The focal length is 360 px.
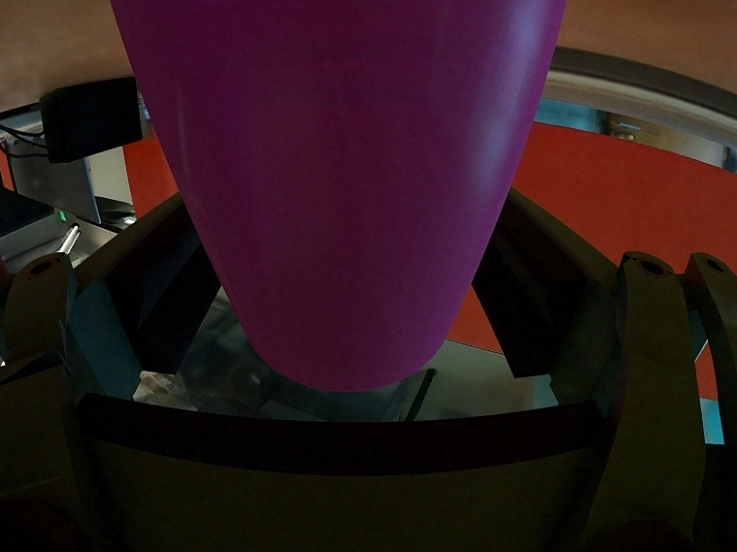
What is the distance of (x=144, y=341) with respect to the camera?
0.054m

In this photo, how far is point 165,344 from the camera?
5.8 centimetres

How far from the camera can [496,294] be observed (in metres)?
0.075

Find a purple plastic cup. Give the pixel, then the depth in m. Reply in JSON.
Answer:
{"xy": [408, 49], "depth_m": 0.028}

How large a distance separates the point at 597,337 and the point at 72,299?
7.6cm

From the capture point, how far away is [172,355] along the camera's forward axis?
58 mm

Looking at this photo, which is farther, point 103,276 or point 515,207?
point 515,207

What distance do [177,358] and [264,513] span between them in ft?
0.159

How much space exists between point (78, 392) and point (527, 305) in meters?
0.083

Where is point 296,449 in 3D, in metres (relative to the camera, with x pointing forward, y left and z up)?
(0.026, 0.005, -0.014)

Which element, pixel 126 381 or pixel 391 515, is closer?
pixel 391 515

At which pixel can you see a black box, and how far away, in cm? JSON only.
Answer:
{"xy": [113, 113], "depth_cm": 37.9}

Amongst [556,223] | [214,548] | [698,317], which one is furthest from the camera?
[556,223]

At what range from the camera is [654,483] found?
0.017m

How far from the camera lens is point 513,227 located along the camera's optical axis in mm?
66

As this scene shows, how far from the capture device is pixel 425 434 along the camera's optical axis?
27 mm

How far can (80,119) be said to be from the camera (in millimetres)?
333

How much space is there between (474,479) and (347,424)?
0.011 metres

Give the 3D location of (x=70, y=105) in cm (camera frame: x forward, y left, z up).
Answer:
(31.1, 38.2, 21.9)
